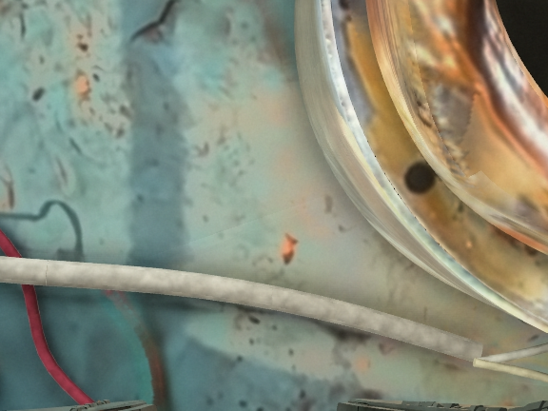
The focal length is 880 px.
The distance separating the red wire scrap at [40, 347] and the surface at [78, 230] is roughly 2.5 cm.
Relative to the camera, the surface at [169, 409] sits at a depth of 17.9 cm.
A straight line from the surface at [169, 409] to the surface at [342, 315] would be 4.0 cm long.
